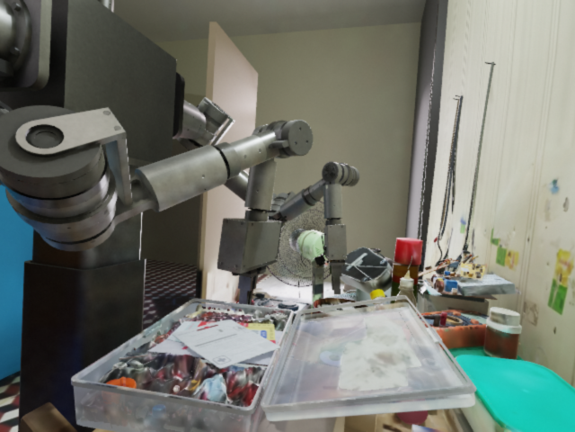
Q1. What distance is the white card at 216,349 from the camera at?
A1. 35.3 cm

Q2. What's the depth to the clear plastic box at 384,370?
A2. 29.3 cm

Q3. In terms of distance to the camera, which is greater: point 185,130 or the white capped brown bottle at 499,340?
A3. point 185,130

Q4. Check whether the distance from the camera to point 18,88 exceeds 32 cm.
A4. yep

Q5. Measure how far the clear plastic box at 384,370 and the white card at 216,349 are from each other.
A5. 18.1 cm

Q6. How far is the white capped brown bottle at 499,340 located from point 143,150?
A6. 75.9 cm

